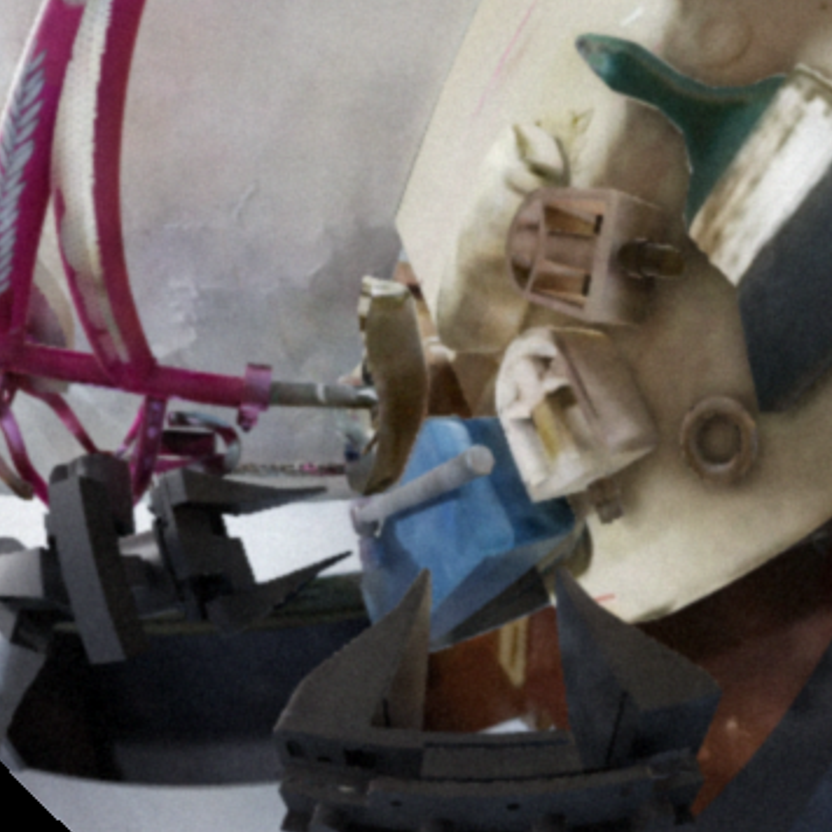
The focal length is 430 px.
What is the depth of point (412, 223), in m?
0.448
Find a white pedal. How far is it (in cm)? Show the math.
Location: (578, 424)
Endpoints: (544, 327), (611, 523)
Size in the image = √((611 - 544)² + (523 - 327)²) = 207 px
Actual size ≈ 9.8 cm
Distance from the camera = focal length · actual size / size in the image = 430 · 9.8 / 207 = 20.4 cm
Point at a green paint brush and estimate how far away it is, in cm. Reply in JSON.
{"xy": [770, 160], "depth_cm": 11.8}
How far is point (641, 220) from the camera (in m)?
0.171
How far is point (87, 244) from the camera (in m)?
0.171
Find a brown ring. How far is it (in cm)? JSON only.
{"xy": [723, 473], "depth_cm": 14.8}
